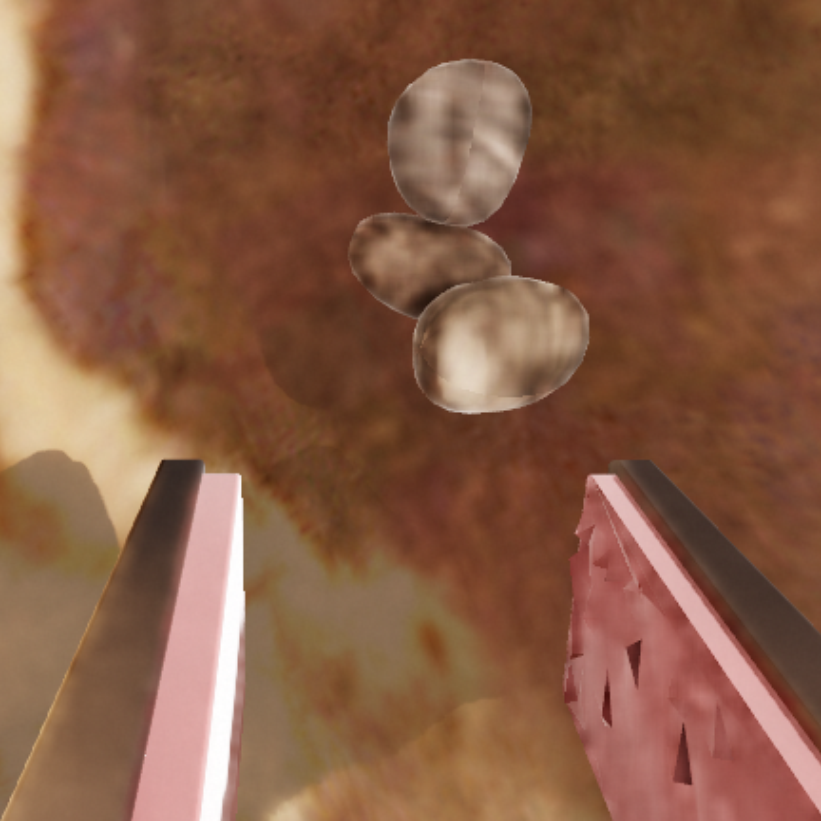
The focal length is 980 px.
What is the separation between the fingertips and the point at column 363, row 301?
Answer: 3.9cm
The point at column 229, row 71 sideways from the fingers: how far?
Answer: left by 1.6cm
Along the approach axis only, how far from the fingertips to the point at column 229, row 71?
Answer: 3.5cm
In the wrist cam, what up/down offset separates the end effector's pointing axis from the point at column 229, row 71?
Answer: up by 4.0cm
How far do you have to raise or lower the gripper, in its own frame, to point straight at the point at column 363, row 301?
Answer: up by 1.5cm
